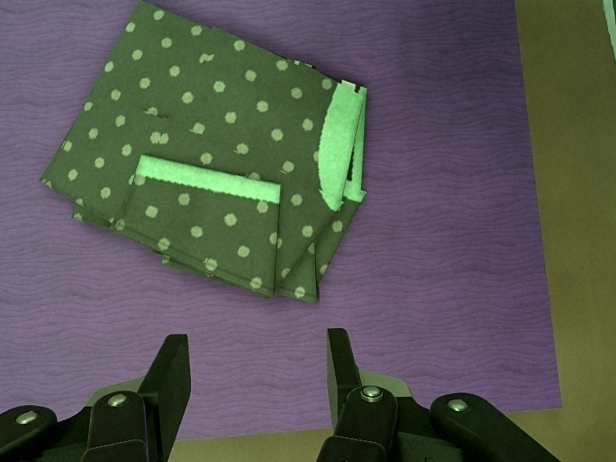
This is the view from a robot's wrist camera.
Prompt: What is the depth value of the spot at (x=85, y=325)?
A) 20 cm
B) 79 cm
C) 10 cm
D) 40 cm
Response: D

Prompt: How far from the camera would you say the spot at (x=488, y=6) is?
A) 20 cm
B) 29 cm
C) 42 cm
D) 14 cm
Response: C

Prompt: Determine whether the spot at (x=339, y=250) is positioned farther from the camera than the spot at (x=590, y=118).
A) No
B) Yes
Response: A

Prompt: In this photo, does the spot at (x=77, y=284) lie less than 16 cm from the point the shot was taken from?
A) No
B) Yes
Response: A

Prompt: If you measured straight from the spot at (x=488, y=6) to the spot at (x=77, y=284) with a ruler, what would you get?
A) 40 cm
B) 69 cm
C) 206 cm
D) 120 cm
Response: A

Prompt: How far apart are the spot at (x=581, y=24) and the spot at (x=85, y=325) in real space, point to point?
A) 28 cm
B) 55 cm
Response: B

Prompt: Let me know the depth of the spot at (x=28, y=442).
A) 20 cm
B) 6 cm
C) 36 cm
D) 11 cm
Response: D

